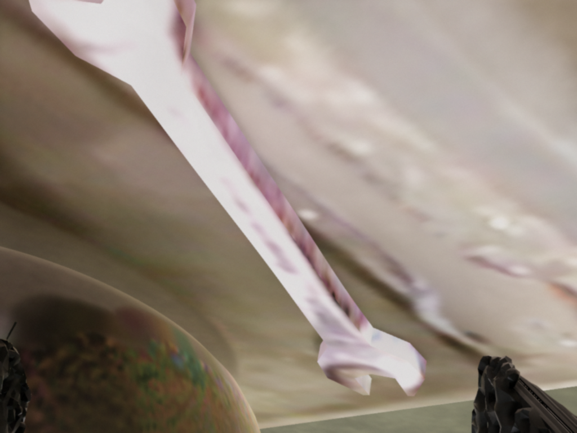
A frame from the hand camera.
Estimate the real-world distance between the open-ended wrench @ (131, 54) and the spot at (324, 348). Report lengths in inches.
4.6
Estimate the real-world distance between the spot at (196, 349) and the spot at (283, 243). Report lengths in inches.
2.2
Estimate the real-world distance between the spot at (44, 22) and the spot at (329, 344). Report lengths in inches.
4.7
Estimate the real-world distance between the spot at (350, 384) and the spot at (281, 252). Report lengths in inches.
3.0
